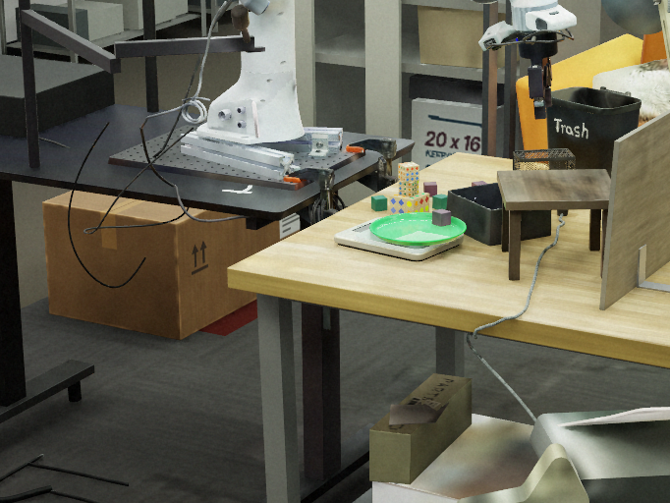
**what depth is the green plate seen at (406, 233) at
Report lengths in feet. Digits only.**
11.3

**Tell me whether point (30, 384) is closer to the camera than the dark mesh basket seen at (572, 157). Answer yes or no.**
no

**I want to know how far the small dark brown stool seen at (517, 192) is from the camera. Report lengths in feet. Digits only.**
10.8

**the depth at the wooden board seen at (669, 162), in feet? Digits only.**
10.7

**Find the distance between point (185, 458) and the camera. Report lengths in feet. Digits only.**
14.3

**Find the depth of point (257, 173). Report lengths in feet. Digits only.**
12.4

